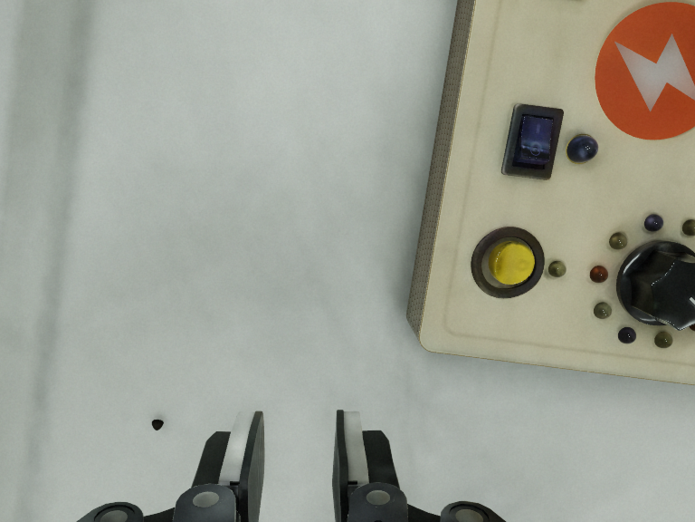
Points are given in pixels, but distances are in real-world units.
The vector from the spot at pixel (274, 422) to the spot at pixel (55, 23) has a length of 16.4 centimeters.
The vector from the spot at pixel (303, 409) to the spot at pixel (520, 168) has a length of 12.3 centimeters.
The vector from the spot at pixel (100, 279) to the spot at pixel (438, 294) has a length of 12.6 centimeters.
